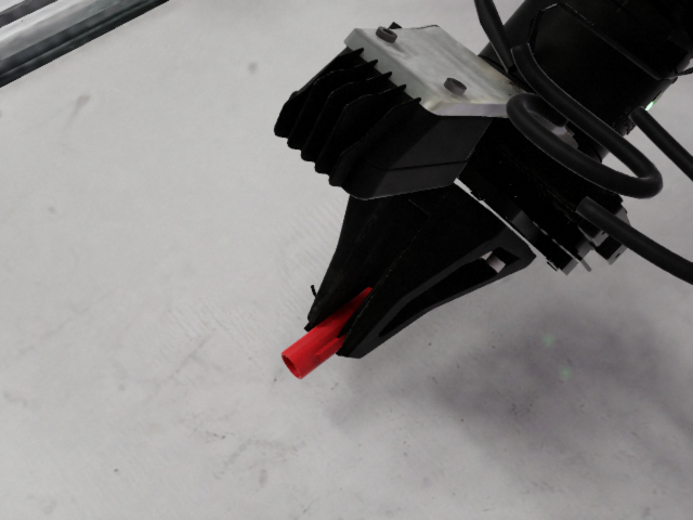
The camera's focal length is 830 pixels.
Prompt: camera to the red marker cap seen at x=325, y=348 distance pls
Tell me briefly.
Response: Approximately 0.297 meters.

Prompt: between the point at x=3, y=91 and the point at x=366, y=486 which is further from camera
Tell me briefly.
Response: My answer is the point at x=3, y=91.

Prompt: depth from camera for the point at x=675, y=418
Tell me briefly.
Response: Estimated at 0.326 meters.

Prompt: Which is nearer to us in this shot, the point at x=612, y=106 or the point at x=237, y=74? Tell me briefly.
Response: It's the point at x=612, y=106.

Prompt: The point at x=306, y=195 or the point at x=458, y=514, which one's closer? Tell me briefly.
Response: The point at x=458, y=514, it seems.

